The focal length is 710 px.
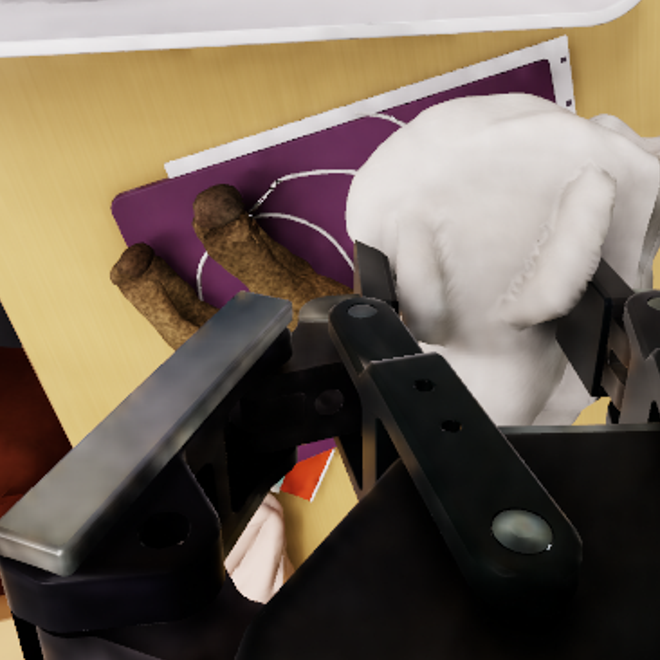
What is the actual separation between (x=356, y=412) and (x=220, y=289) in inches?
14.46

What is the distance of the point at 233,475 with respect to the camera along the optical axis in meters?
0.124

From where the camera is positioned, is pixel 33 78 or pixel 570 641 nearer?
pixel 570 641

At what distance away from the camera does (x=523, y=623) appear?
2.92 inches

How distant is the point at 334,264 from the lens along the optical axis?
484mm

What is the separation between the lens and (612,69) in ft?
1.443

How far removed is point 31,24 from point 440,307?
0.774ft

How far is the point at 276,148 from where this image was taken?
0.434 m

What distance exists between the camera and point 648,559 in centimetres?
8.0

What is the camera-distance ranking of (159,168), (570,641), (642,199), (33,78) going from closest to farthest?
(570,641) < (642,199) < (33,78) < (159,168)

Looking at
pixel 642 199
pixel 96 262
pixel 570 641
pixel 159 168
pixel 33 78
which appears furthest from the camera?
pixel 96 262

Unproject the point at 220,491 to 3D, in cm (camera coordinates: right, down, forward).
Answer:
(-1.6, 2.3, 10.9)

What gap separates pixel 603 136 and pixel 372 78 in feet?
0.996

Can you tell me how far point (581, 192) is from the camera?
143 mm

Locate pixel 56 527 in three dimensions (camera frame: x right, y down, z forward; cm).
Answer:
(-2.9, 2.1, 7.8)

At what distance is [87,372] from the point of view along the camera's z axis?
1.700ft

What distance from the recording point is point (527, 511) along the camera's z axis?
0.078 m

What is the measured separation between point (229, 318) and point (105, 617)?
50mm

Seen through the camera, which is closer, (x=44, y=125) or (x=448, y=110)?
(x=448, y=110)

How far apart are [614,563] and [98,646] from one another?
0.184ft

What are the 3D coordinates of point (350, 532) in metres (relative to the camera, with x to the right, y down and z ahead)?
(0.002, 0.023, 0.085)

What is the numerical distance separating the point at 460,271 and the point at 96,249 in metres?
0.370
